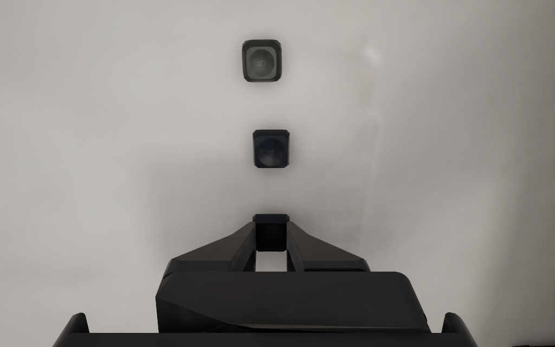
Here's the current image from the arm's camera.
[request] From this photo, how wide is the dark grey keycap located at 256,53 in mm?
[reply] 17 millimeters
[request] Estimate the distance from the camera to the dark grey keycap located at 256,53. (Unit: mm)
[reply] 181 millimeters
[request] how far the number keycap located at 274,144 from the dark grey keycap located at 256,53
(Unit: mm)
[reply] 42 millimeters
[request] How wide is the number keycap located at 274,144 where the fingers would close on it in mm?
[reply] 18 millimeters
